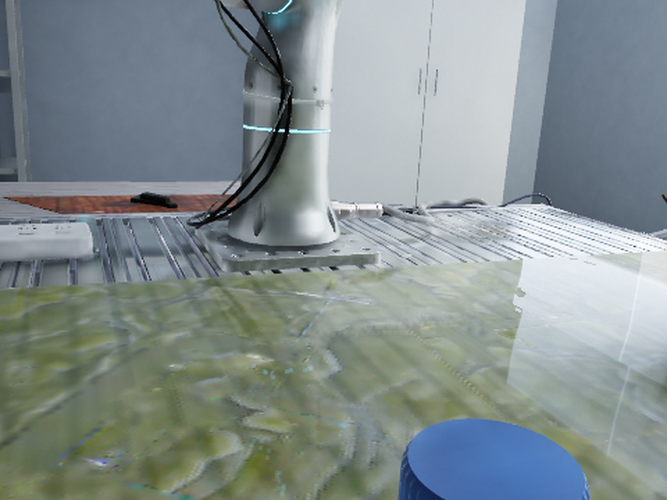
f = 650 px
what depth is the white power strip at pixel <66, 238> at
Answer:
33.0 inches
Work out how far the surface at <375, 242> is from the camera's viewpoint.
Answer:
40.8 inches
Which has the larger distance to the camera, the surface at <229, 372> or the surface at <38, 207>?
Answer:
the surface at <38, 207>
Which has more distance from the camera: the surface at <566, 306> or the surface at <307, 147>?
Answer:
the surface at <307, 147>
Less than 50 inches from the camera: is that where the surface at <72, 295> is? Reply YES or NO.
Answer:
YES
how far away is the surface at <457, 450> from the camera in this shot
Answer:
4.3 inches
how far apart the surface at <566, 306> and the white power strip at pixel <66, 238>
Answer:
24.7 inches
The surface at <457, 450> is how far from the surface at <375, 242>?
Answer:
36.5 inches
